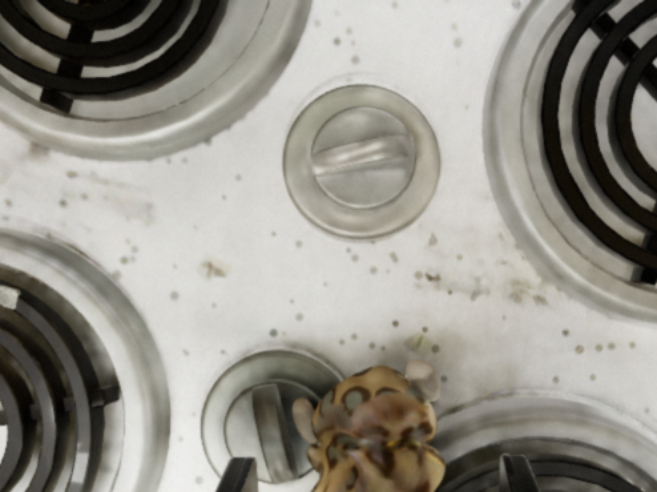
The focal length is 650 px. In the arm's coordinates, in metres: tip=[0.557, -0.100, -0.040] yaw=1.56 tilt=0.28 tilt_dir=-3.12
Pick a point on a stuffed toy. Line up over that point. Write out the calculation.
Stuffed toy: at (385, 416)
Where the gripper would land: (378, 470)
Gap right in the image ~ 0.002 m
Gap up in the image ~ 0.015 m
Image right, in the arm's axes = (cos(yaw), sin(yaw)) = (cos(1.56), sin(1.56)) = (0.011, 1.000)
Image up, in the arm's axes = (-sin(yaw), cos(yaw)) = (-1.000, 0.011)
Move = gap right * image right + gap up * image up = 0.002 * (0.011, 1.000) + 0.015 * (-1.000, 0.011) = (-0.015, 0.002) m
Goal = tip + move = (0.557, -0.100) + (-0.015, 0.002) = (0.542, -0.098) m
Distance to move = sqrt((-0.015)**2 + 0.002**2) = 0.015 m
Lined up to begin with (within 0.02 m)? 0.015 < 0.02, so yes
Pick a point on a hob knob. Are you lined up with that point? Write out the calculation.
Hob knob: at (342, 157)
Where the gripper would land: (378, 470)
Gap right in the image ~ -0.012 m
Gap up in the image ~ 0.092 m
Image right, in the arm's axes = (cos(yaw), sin(yaw)) = (cos(1.56), sin(1.56)) = (0.011, 1.000)
Image up, in the arm's axes = (-sin(yaw), cos(yaw)) = (-1.000, 0.011)
Move = gap right * image right + gap up * image up = -0.012 * (0.011, 1.000) + 0.092 * (-1.000, 0.011) = (-0.092, -0.011) m
Goal = tip + move = (0.557, -0.100) + (-0.092, -0.011) = (0.465, -0.111) m
Distance to move = sqrt((-0.092)**2 + (-0.011)**2) = 0.093 m
Lined up (within 0.02 m)? 0.093 >= 0.02, so no
